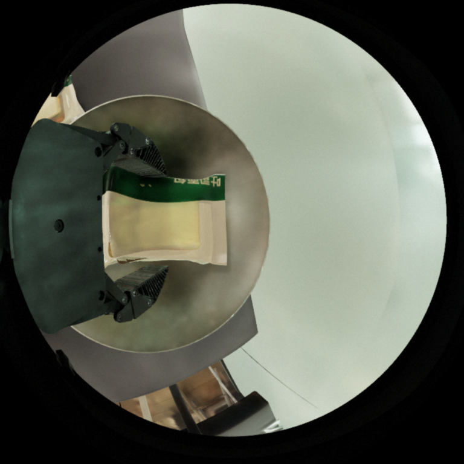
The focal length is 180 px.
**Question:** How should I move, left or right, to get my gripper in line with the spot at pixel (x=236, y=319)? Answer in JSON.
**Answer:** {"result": "right"}

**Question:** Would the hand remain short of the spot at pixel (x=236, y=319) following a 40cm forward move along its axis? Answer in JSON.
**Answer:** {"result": false}

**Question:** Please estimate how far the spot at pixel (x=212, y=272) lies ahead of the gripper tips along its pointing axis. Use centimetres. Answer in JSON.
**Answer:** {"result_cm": 7.0}

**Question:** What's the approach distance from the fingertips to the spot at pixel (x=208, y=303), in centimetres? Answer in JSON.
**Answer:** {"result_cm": 3.7}

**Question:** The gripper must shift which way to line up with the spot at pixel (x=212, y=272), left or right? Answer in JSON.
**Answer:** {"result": "right"}

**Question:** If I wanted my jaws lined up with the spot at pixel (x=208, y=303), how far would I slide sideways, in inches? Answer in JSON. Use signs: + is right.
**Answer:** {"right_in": 1.7}

